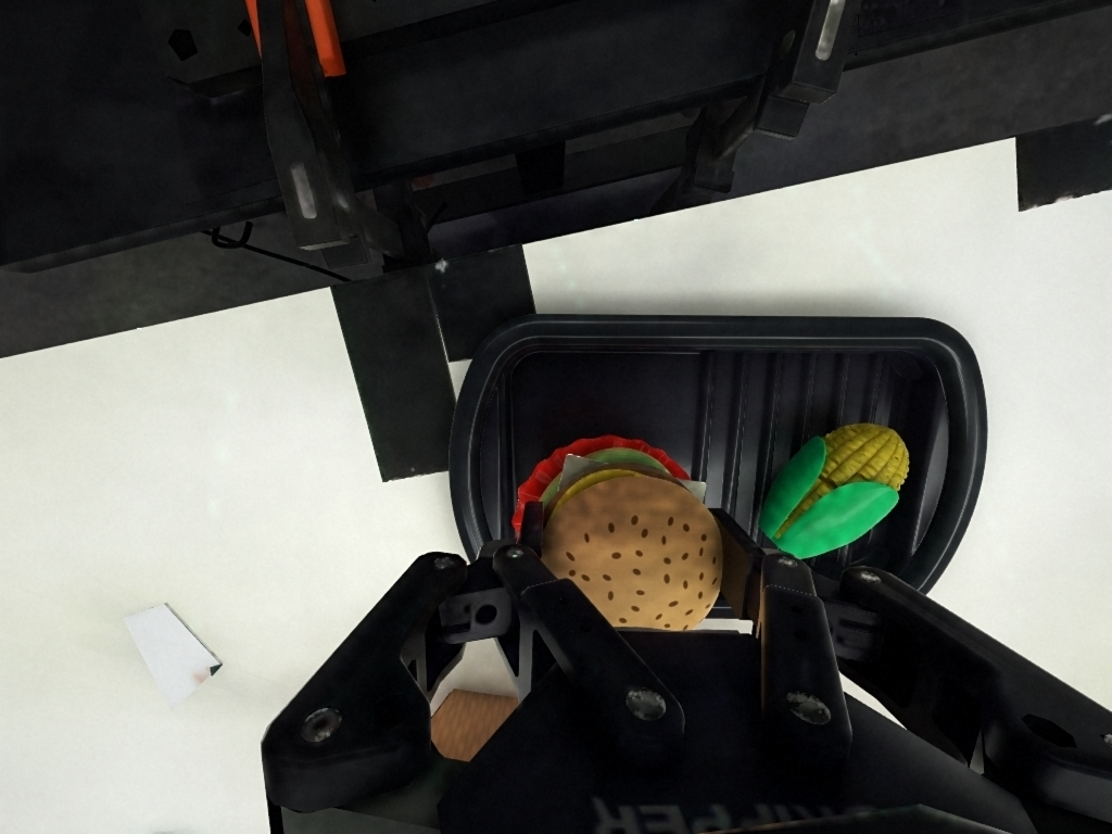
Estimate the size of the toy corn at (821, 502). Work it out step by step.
Physical size ≈ 7.5 cm
Edges: (778, 547), (894, 430)
Size in pixels = √((894 − 778)² + (547 − 430)²) = 165 px
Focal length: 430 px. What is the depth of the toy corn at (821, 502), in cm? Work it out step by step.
Depth = focal length × physical size ÷ size in pixels = 430 × 7.5 ÷ 165 = 19.5 cm
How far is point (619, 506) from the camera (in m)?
0.136
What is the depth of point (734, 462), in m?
0.230
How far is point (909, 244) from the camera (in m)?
0.212
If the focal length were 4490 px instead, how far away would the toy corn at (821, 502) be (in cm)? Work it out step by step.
Depth = focal length × physical size ÷ size in pixels = 4490 × 7.5 ÷ 165 = 204.1 cm
